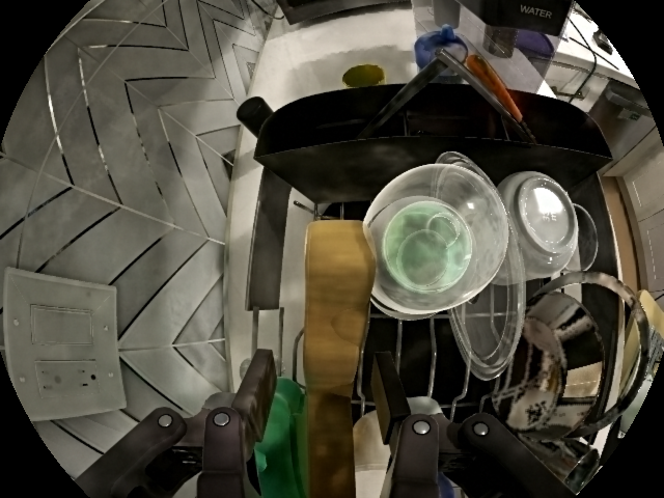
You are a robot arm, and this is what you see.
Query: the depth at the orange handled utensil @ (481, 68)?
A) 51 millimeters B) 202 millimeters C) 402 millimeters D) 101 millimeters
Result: D) 101 millimeters
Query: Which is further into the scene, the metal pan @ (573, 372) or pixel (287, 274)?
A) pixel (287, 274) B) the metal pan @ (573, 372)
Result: A) pixel (287, 274)
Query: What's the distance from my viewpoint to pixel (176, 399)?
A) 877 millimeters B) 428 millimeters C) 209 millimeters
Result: C) 209 millimeters
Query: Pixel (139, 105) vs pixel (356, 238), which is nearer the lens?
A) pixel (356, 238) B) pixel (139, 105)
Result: A) pixel (356, 238)
